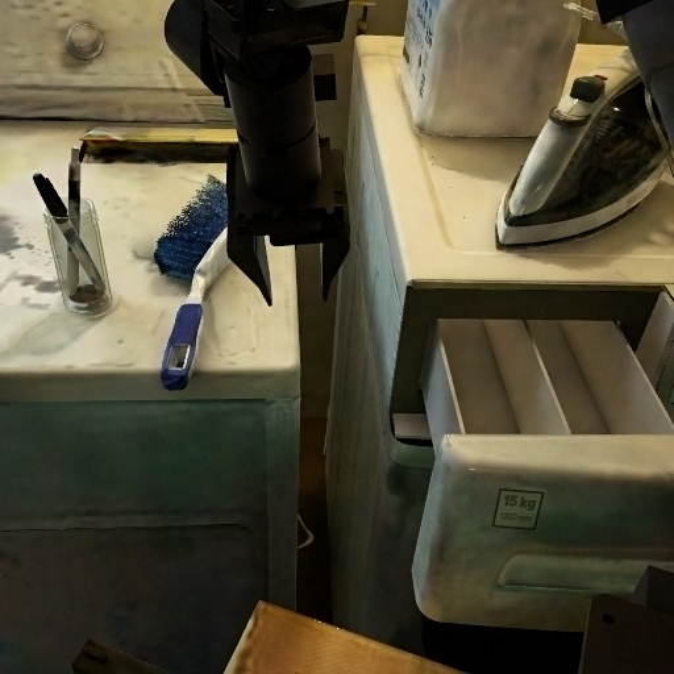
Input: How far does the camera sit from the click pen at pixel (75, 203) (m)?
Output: 0.649m
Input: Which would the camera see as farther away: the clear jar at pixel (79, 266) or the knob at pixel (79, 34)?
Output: the knob
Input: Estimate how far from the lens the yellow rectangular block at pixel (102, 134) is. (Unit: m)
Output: 0.931m
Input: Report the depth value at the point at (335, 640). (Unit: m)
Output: 0.553m
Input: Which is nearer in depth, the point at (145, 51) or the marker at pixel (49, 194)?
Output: the marker at pixel (49, 194)
